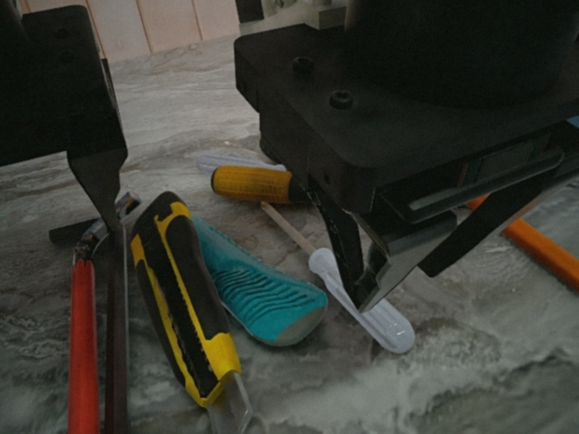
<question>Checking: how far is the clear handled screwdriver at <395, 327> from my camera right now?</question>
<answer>21.3 cm</answer>
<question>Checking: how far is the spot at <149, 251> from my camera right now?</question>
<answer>26.7 cm</answer>
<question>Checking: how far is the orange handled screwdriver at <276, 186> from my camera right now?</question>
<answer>31.9 cm</answer>
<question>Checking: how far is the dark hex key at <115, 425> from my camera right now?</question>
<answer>19.4 cm</answer>
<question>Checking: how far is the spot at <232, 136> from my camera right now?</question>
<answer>43.1 cm</answer>
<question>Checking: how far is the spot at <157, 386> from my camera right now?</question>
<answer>22.0 cm</answer>
